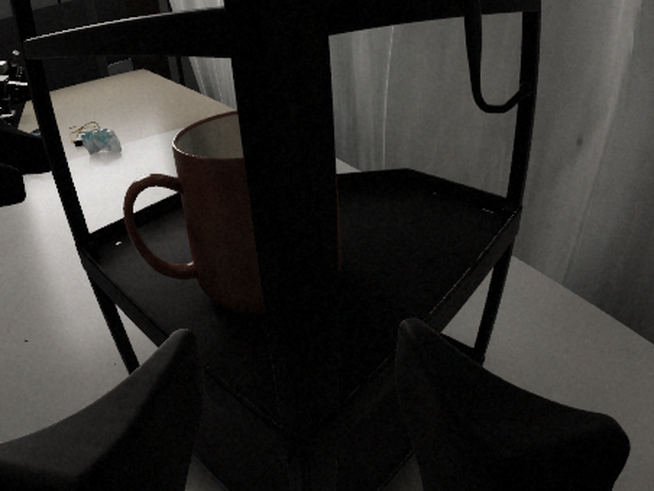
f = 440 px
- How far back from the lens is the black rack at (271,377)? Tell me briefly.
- Roughly 192 mm from the viewpoint.
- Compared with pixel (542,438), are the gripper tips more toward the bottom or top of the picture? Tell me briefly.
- The gripper tips are closer to the top edge than pixel (542,438).
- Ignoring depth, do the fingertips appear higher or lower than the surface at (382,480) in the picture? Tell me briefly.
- The fingertips are higher in the picture.
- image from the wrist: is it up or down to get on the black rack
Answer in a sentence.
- Move down in the image.
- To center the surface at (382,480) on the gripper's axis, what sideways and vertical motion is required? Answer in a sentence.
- Move the gripper 73 mm to the right and 198 mm down.
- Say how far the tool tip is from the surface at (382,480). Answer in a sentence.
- The gap is 236 mm.
